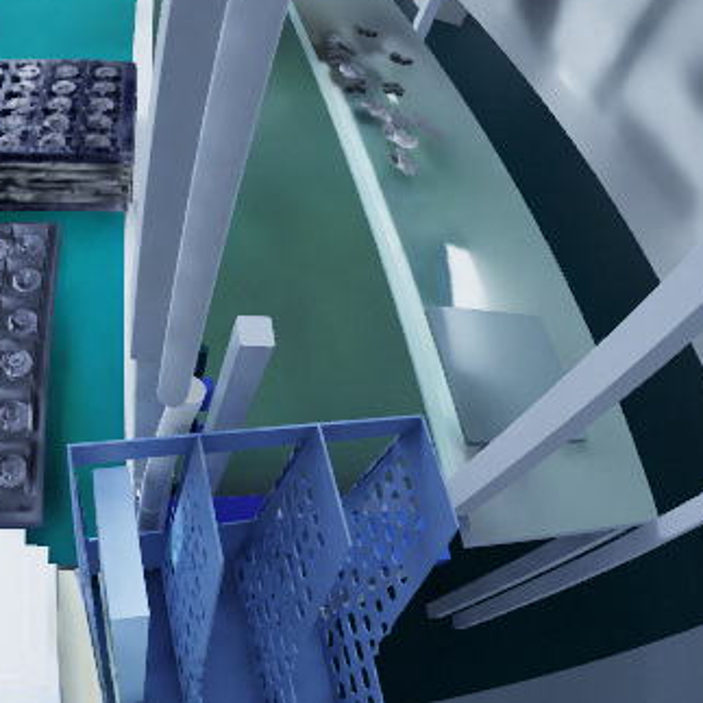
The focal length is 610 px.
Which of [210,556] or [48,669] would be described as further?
[48,669]

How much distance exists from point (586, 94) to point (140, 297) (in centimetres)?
111.7

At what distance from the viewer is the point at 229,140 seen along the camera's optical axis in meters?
0.206

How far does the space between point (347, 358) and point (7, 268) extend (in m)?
0.483

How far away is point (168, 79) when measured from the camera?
21.3 cm

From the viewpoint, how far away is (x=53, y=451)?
627 mm

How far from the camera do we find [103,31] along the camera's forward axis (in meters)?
1.198

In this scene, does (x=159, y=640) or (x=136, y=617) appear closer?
(x=136, y=617)

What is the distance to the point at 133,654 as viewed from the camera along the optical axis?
0.374 meters

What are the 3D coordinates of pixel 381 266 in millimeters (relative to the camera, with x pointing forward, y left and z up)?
(997, -51, 139)

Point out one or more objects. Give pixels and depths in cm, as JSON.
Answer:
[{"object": "blue plastic basket", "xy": [223, 614], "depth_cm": 58.6}]

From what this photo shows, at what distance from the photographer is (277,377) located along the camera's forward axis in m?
0.798

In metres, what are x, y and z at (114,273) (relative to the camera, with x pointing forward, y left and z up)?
(0.803, 0.327, 0.116)

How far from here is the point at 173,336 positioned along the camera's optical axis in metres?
0.298

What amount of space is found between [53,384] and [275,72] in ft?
3.036

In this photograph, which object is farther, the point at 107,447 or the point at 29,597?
the point at 29,597

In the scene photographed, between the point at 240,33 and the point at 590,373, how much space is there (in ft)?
1.503

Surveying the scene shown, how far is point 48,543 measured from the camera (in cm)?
56.6
